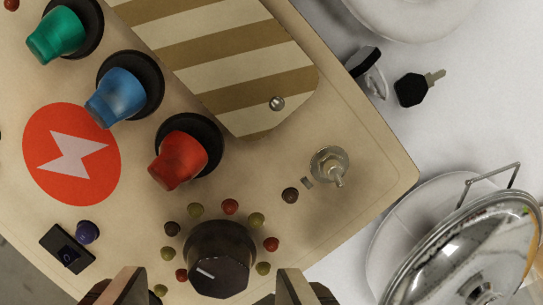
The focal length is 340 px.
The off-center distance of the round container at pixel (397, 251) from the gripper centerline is 7.9 centimetres to the right.
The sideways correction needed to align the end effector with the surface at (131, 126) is 2.6 centimetres to the left.
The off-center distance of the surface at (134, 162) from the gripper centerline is 2.6 centimetres to the left.
